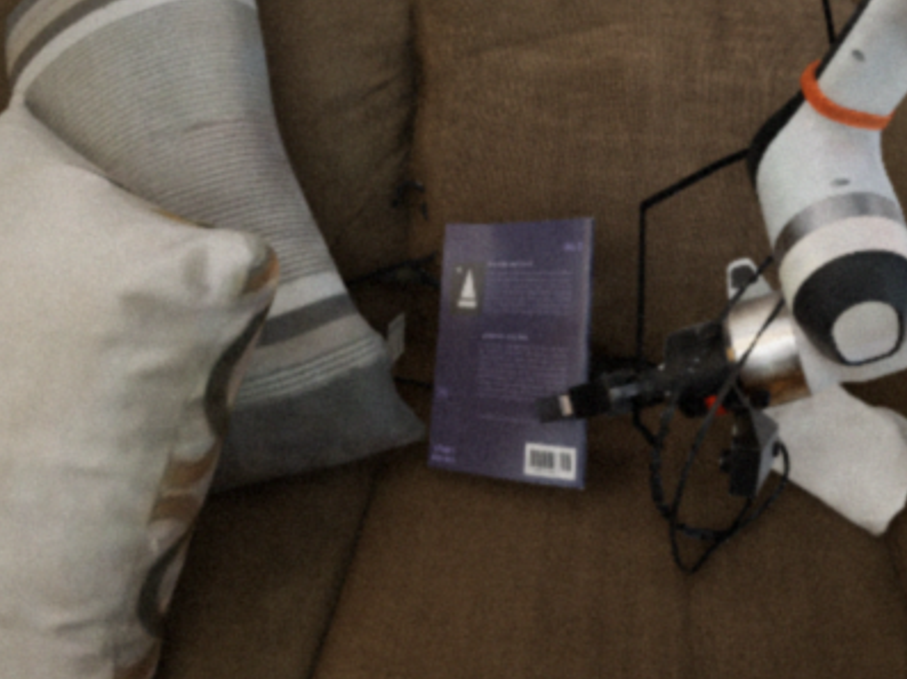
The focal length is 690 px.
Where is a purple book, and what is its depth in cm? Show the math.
Location: (517, 307)
Opposite edges: (505, 477), (524, 222)
Size in pixels = √((524 - 505)² + (477 - 222)²) = 256 px
True size ≈ 23.3 cm
Depth = focal length × true size / size in pixels = 690 × 23.3 / 256 = 62.8 cm
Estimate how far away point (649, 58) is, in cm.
66.5
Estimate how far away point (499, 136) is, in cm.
70.2
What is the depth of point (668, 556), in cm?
56.6
